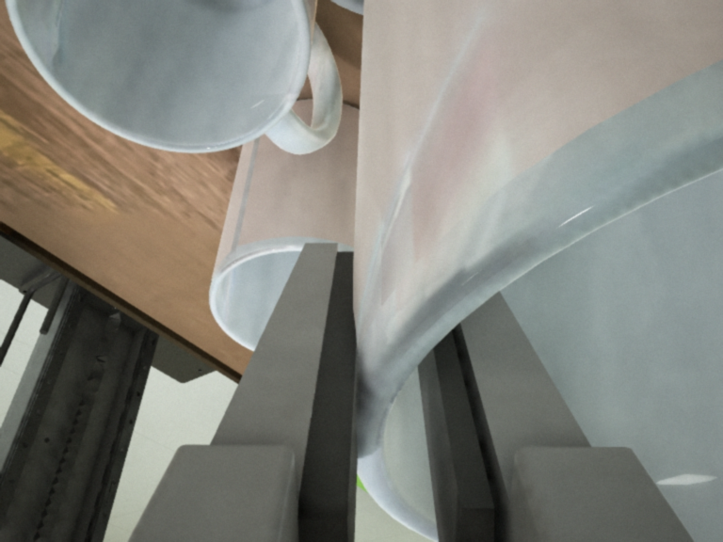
Pixel x=40, y=265 or pixel x=21, y=488: which one is farther away from the camera? pixel x=40, y=265
Work out how far pixel x=42, y=82 is from the camera's viewpoint. A rough figure will do. approximately 12 in
Estimate the camera's range to pixel x=96, y=246. A rough figure will do. approximately 15 in
For this image, is the camera closer to pixel x=232, y=327 or not, when compared with pixel x=329, y=240? (yes/no) no
Please determine how far apart pixel x=96, y=246 and pixel x=42, y=82 are. A rough figure will do. approximately 5 in
